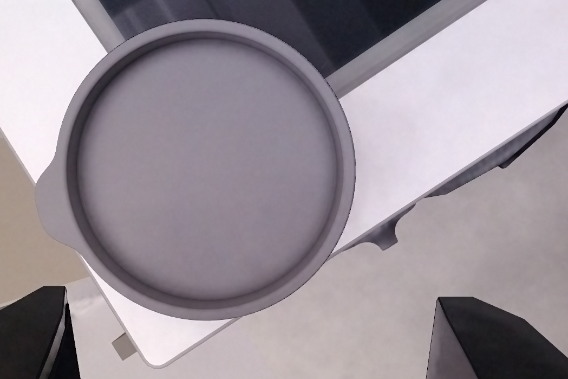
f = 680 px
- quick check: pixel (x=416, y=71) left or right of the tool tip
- right
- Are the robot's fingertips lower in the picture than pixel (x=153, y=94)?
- yes
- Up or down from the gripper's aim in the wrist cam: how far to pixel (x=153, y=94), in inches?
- 0.8 inches up
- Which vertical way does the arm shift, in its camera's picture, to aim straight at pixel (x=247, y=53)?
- up
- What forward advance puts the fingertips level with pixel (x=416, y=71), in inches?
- 5.5 inches
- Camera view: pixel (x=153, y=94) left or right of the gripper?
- left
